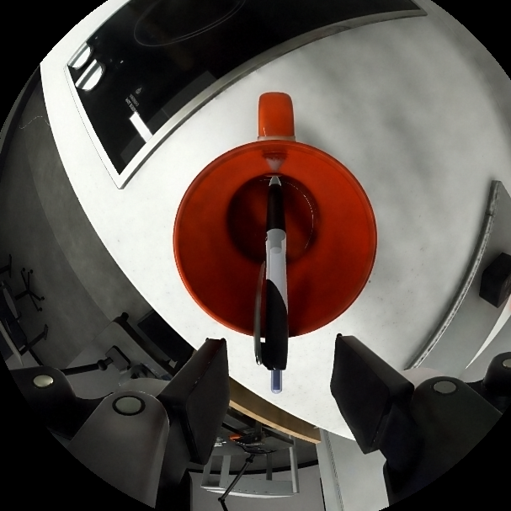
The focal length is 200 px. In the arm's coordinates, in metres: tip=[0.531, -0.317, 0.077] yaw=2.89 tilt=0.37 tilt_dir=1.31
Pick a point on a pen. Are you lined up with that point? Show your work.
Pen: pixel (276, 282)
Spot straight below the gripper: (280, 351)
Offset right in the picture ≈ -0.001 m
Offset up in the picture ≈ 0.019 m
Picture right, in the arm's axes = (cos(yaw), sin(yaw)) = (cos(2.89), sin(2.89)) = (-0.969, 0.249)
Picture up, in the arm's axes = (-sin(yaw), cos(yaw)) = (-0.249, -0.969)
Move = offset right * picture right + offset up * picture up = -0.001 * (-0.969, 0.249) + 0.019 * (-0.249, -0.969) = (-0.004, -0.019) m
New position = tip + move = (0.531, -0.317) + (-0.004, -0.019) = (0.527, -0.336) m
Distance to move = sqrt((-0.004)^2 + (-0.019)^2) = 0.019 m
Lined up (within 0.02 m)? 0.019 < 0.02, so yes
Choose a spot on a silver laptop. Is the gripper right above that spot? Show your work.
Silver laptop: pixel (439, 351)
Spot straight below the gripper: (280, 351)
Offset right in the picture ≈ 0.250 m
Offset up in the picture ≈ -0.143 m
Picture right, in the arm's axes = (cos(yaw), sin(yaw)) = (cos(2.89), sin(2.89)) = (-0.969, 0.249)
Picture up, in the arm's axes = (-sin(yaw), cos(yaw)) = (-0.249, -0.969)
Move = offset right * picture right + offset up * picture up = 0.250 * (-0.969, 0.249) + (-0.143) * (-0.249, -0.969) = (-0.207, 0.201) m
New position = tip + move = (0.531, -0.317) + (-0.207, 0.201) = (0.324, -0.116) m
Distance to move = sqrt((-0.207)^2 + 0.201^2) = 0.289 m
Lined up (within 0.02 m)? 0.289 >= 0.02, so no
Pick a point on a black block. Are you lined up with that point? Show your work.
Black block: pixel (487, 290)
Spot straight below the gripper: (280, 351)
Offset right in the picture ≈ 0.291 m
Offset up in the picture ≈ -0.039 m (measured in the arm's xy plane; from this camera angle, the point appears above the landing spot)
Picture right, in the arm's axes = (cos(yaw), sin(yaw)) = (cos(2.89), sin(2.89)) = (-0.969, 0.249)
Picture up, in the arm's axes = (-sin(yaw), cos(yaw)) = (-0.249, -0.969)
Move = offset right * picture right + offset up * picture up = 0.291 * (-0.969, 0.249) + (-0.039) * (-0.249, -0.969) = (-0.272, 0.110) m
New position = tip + move = (0.531, -0.317) + (-0.272, 0.110) = (0.259, -0.207) m
Distance to move = sqrt((-0.272)^2 + 0.110^2) = 0.293 m
Lined up (within 0.02 m)? 0.293 >= 0.02, so no
